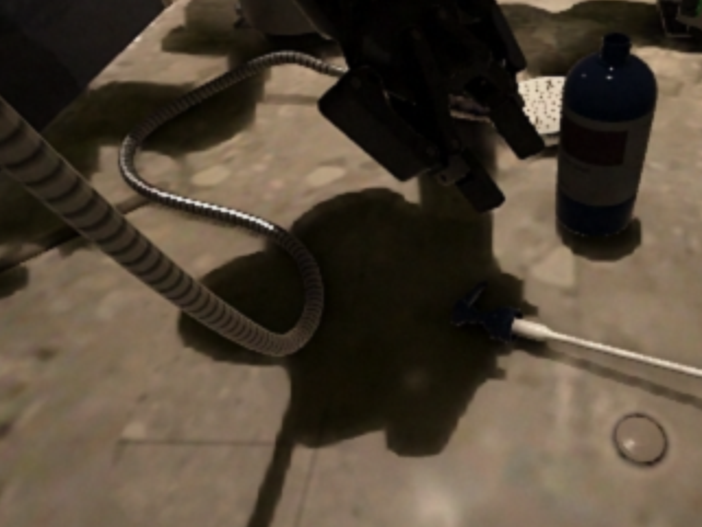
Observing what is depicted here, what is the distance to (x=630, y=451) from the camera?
0.30 meters

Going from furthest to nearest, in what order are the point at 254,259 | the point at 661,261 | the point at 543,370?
the point at 254,259, the point at 661,261, the point at 543,370

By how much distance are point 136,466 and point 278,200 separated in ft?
0.86

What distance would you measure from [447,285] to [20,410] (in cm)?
31.4

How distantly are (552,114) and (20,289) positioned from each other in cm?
50.4

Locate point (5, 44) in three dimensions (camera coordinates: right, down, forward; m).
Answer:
(-0.336, -0.229, 0.703)

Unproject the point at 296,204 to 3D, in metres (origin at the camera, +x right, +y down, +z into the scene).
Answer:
(-0.039, -0.055, 0.554)

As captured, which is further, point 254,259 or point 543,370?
point 254,259

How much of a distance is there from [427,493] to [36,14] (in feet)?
2.29

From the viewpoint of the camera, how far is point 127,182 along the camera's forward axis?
0.62 metres

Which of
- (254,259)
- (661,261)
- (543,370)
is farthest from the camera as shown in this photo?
(254,259)

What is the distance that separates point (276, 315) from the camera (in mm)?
462

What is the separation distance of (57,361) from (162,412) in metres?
0.11

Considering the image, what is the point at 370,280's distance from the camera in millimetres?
463

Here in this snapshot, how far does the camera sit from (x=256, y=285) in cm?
49.0

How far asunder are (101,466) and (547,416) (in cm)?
29.4

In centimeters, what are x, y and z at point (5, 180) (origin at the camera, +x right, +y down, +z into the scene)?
(-32.8, -8.3, 68.0)

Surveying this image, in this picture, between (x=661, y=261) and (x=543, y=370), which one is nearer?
(x=543, y=370)

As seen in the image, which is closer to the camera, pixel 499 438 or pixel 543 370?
pixel 499 438

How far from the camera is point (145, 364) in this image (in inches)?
18.14

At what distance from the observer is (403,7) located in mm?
287

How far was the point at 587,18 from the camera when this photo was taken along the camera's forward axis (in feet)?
2.31

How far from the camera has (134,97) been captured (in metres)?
0.76
